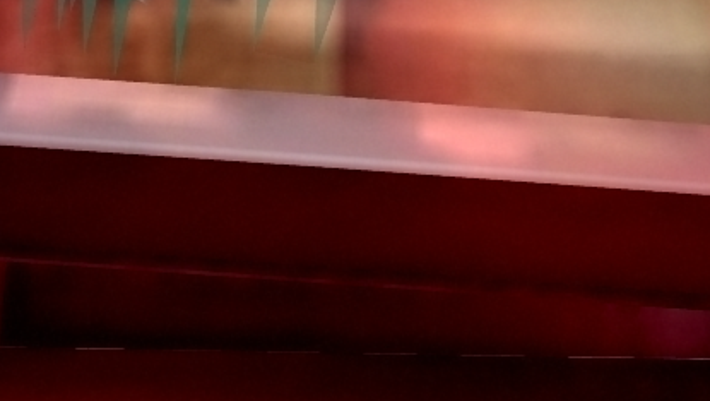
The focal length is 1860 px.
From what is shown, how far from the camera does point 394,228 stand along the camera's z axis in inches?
12.71

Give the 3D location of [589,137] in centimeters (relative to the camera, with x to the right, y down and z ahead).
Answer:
(4.1, -1.1, 32.7)

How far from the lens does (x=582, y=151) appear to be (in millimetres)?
324

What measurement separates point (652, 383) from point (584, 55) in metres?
0.067

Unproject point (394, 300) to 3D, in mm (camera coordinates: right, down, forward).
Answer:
(9, 23, 424)

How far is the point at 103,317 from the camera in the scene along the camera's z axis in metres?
0.413

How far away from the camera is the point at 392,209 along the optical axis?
12.62 inches

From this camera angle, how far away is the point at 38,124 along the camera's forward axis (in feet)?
1.036

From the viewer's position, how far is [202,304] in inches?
16.47

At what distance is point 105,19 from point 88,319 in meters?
0.074

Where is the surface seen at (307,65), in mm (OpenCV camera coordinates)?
(-9, -27, 370)

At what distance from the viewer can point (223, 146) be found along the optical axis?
0.316 m

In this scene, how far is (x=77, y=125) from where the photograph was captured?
1.038 feet

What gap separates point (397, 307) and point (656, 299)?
4.00 inches

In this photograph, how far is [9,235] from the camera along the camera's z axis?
32.3 centimetres
